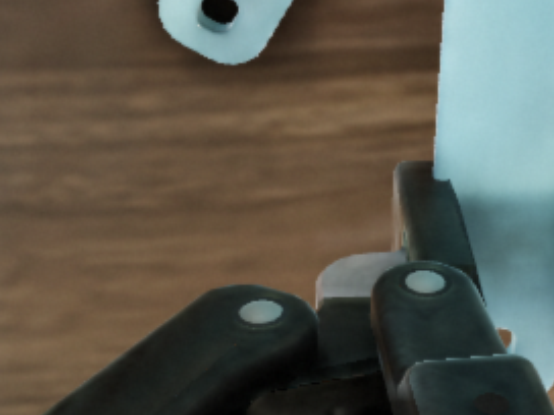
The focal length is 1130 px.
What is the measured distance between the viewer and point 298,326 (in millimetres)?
118

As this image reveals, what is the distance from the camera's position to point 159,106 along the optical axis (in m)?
0.23

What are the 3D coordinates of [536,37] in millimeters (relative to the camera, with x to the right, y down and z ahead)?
(34, -22, 144)

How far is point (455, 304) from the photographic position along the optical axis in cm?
12.1

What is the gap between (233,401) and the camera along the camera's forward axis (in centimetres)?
11.2

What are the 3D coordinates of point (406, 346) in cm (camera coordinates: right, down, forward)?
(1.3, 1.4, 11.3)

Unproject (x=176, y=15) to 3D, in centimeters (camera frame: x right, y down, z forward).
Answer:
(-1.9, -3.7, 21.6)

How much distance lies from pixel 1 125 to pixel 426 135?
8.6 cm

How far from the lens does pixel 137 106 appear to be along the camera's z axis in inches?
9.08

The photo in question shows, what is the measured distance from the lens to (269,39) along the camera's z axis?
8.85 inches

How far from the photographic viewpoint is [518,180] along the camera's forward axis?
156 mm

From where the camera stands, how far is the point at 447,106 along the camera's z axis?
15.1 cm

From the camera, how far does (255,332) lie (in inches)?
4.59
